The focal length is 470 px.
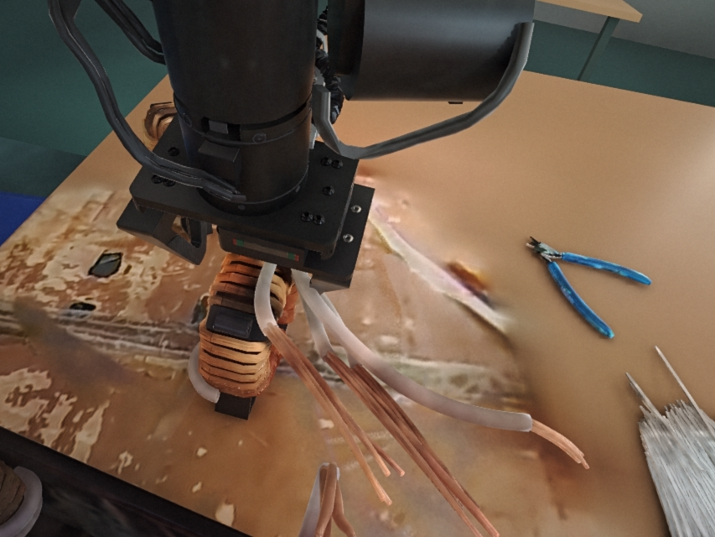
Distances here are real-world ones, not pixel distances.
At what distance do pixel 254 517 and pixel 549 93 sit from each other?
3.363ft

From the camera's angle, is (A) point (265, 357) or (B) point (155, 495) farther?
(A) point (265, 357)

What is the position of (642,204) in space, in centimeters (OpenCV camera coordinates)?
(42.3, -9.5, 72.0)

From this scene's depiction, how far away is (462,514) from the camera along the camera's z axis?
0.540ft

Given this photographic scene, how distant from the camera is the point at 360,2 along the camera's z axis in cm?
15.1

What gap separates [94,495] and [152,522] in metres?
0.03

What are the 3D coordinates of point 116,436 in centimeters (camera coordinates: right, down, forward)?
(-16.5, 11.5, 31.7)

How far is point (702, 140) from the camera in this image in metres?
0.98

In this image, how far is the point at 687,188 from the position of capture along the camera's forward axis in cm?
79.2

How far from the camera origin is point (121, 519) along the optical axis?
0.24 metres

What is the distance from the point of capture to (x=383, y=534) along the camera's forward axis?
30.5 centimetres

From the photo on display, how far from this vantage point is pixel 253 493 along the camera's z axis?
0.31 metres

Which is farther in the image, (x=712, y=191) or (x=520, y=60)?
(x=712, y=191)

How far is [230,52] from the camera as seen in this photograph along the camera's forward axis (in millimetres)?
149

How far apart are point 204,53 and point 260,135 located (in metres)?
0.04

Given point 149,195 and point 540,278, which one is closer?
point 149,195

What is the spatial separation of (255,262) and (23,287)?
243 millimetres
